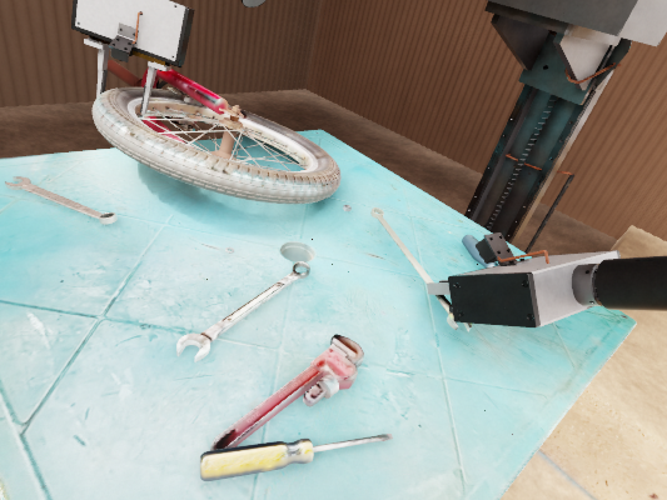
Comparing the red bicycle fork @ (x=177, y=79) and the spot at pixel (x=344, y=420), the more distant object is the red bicycle fork @ (x=177, y=79).
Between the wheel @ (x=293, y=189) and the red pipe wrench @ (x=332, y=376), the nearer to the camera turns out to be the red pipe wrench.
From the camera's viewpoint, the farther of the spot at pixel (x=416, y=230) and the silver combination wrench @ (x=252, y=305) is the spot at pixel (x=416, y=230).
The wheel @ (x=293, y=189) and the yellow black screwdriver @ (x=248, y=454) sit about 0.365 m from each other.
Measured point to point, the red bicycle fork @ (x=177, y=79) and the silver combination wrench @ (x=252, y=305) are 0.478 m apart.
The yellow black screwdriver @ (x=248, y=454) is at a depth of 0.338 m.
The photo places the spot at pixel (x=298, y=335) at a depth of 0.484 m.
